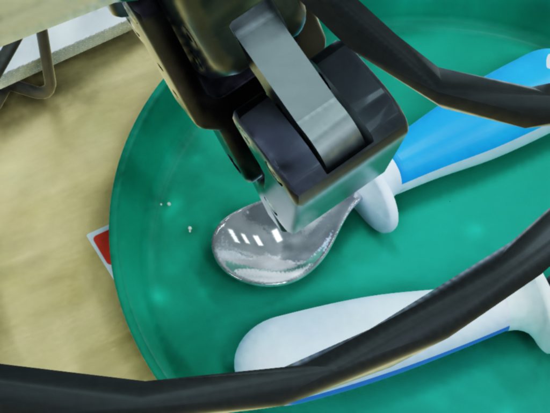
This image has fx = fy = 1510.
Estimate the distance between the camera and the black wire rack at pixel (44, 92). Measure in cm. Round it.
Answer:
45
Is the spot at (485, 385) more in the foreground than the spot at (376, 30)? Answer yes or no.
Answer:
No.
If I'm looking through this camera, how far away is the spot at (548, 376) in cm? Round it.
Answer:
40
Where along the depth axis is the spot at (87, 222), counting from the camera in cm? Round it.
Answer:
43
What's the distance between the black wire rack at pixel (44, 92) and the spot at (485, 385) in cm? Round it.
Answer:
16
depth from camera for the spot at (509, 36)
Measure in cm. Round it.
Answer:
47
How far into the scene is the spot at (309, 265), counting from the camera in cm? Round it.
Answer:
41
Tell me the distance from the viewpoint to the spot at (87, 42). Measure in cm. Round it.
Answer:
45
